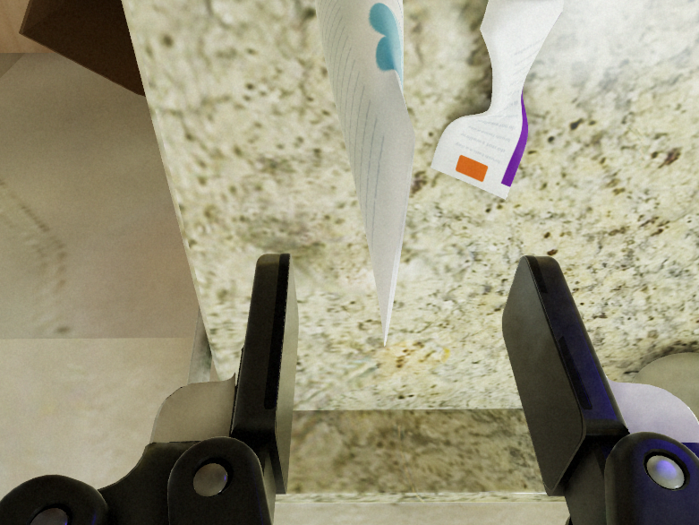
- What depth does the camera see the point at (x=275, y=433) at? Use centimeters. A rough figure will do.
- About 8cm.
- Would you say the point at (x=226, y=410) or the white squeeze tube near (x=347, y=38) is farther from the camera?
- Farther: the white squeeze tube near (x=347, y=38)
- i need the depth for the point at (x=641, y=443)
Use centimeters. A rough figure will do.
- 8cm.
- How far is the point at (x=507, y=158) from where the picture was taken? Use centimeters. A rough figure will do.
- 30cm or so.
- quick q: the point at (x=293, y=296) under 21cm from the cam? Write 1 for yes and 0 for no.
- 1
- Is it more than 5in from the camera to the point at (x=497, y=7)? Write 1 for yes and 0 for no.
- 1
